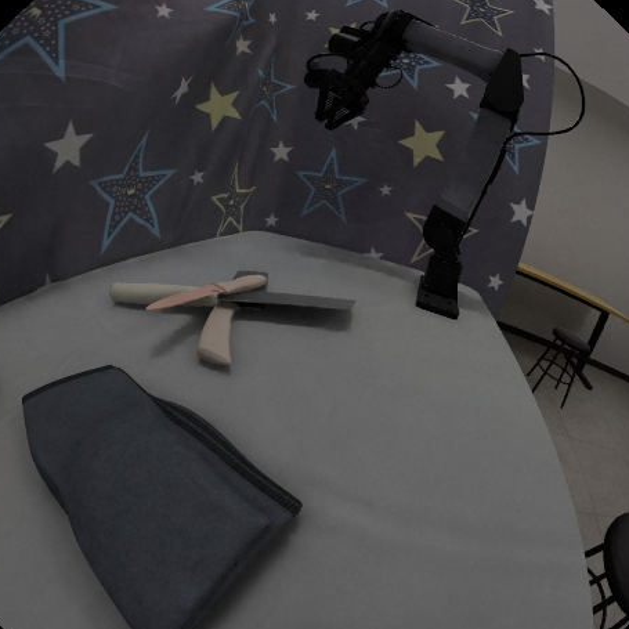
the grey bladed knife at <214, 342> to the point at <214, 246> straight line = 38.1 cm
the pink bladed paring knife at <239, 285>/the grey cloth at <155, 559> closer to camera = The grey cloth
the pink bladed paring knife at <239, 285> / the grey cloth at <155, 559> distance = 27.4 cm
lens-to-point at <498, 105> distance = 31.5 cm
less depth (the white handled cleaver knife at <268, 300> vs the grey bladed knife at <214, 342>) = The grey bladed knife
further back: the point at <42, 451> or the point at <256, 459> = The point at <256, 459>
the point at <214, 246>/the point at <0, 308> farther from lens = The point at <214, 246>
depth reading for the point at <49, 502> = 8.2 cm
